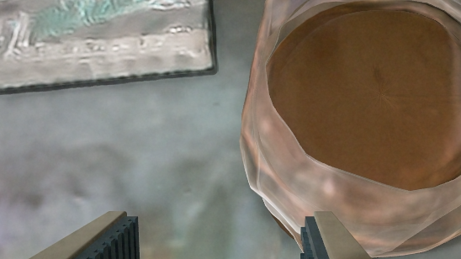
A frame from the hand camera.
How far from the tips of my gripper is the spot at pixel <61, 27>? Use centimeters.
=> around 26.5 cm
